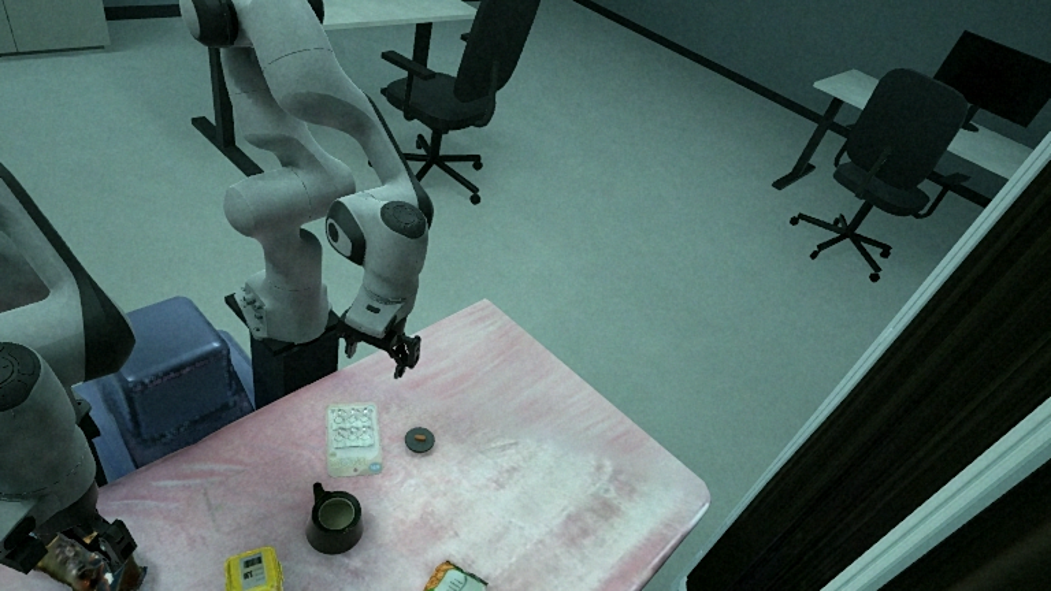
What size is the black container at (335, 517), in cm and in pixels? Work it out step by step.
Real span: about 9.1 cm
Edge pixels: (309, 515), (363, 526)
Span in pixels = sqrt((363 - 309)^2 + (526 - 515)^2) = 55 px
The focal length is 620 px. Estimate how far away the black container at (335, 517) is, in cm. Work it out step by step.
Depth = focal length * real span / span in pixels = 620 * 9.1 / 55 = 102.6 cm
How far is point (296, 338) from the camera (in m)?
1.335
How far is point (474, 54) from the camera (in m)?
2.662
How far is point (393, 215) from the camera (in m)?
0.898
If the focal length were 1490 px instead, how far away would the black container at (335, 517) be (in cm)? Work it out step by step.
Depth = focal length * real span / span in pixels = 1490 * 9.1 / 55 = 246.5 cm
